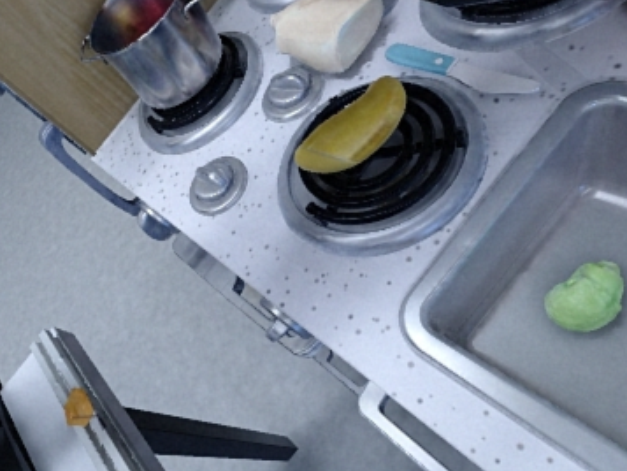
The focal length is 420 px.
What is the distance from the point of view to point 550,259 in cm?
29.8

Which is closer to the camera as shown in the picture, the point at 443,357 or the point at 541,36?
the point at 443,357

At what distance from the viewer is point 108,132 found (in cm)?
42.6

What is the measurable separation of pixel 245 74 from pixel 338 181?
6.50 inches

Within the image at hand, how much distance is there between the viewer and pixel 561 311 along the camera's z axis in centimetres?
25.8

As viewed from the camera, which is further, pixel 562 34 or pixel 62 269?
pixel 62 269

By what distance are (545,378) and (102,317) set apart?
1.16 metres

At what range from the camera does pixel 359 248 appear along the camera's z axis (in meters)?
0.26

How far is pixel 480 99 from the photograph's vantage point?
0.29 meters

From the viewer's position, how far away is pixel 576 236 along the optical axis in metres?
0.30

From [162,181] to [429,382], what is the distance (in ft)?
0.90

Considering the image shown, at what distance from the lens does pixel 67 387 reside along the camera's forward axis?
0.28m

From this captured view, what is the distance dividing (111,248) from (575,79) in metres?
1.26

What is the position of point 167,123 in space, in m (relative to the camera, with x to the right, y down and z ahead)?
(-0.132, -0.096, 0.369)

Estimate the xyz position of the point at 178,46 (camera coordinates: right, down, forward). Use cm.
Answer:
(-10.9, -14.4, 33.3)

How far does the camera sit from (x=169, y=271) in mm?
1120

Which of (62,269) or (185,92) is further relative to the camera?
(62,269)

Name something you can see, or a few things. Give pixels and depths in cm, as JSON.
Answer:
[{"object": "silver metal pot", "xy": [169, 71], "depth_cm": 34.1}, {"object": "light green vegetable", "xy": [594, 306], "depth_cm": 24.8}, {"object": "light blue handled knife", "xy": [494, 85], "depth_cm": 28.9}, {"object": "yellow banana", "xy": [348, 130], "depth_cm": 25.2}, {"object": "cream white lumpy block", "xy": [317, 37], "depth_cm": 32.3}]
